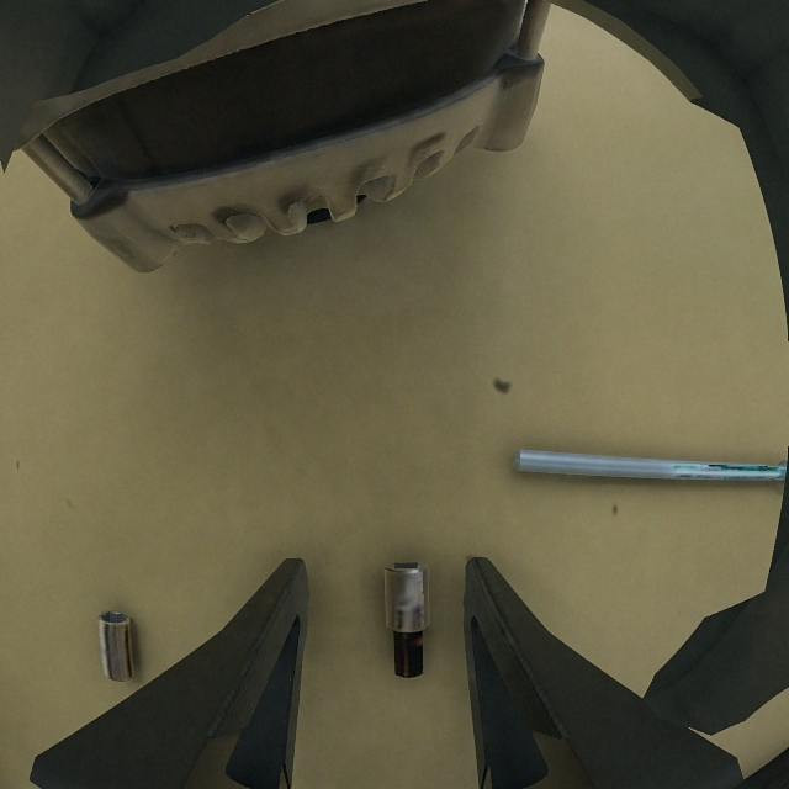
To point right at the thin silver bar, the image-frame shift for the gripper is up.
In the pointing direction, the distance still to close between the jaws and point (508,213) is 3 inches.
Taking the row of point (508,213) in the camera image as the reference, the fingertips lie below it.
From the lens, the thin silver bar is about 4 inches away.
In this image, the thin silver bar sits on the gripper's right.
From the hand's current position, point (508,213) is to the right.
